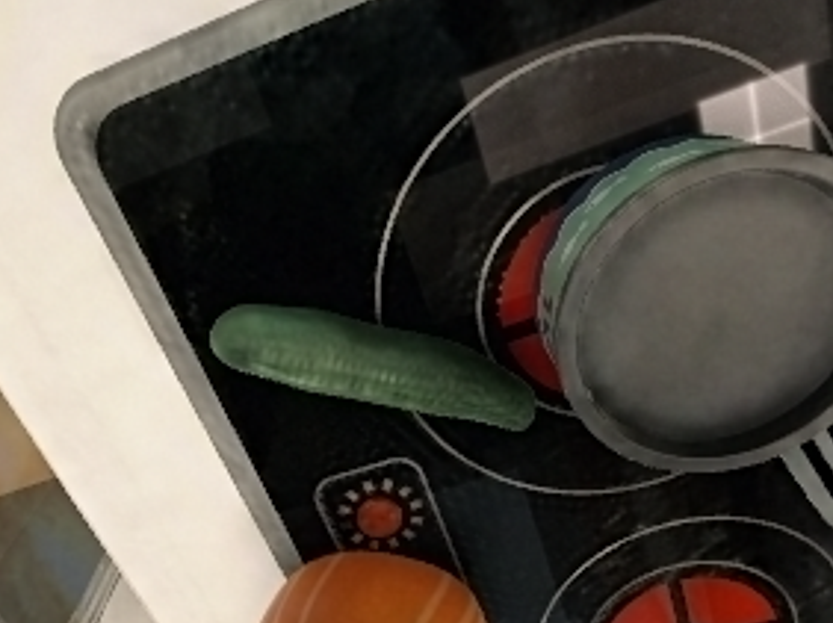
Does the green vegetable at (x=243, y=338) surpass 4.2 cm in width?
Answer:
No.
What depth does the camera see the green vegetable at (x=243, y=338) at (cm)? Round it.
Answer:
15 cm.
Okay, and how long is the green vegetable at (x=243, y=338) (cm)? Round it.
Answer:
7 cm.
